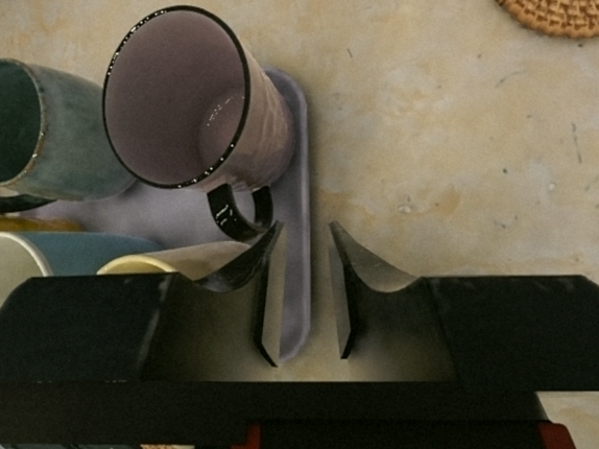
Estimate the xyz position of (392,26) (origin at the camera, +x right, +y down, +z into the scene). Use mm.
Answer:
(65, -138, 192)

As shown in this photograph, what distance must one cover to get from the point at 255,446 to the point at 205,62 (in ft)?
0.667

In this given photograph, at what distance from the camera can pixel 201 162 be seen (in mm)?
219

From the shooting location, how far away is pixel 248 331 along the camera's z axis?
7.4cm

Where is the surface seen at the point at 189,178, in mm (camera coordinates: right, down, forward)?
(-74, -31, 185)

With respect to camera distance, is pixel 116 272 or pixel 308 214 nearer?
pixel 116 272

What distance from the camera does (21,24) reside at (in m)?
0.293

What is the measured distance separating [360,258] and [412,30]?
183mm

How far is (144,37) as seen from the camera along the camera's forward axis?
0.147 meters

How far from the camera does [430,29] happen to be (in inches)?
7.33

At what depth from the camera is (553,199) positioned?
171 mm

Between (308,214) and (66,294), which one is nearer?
(66,294)

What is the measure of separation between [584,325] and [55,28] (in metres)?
0.430

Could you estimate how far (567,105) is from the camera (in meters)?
0.167

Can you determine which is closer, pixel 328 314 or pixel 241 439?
pixel 241 439

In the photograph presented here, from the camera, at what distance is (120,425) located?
0.026 meters

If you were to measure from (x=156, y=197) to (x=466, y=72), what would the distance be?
0.259 meters
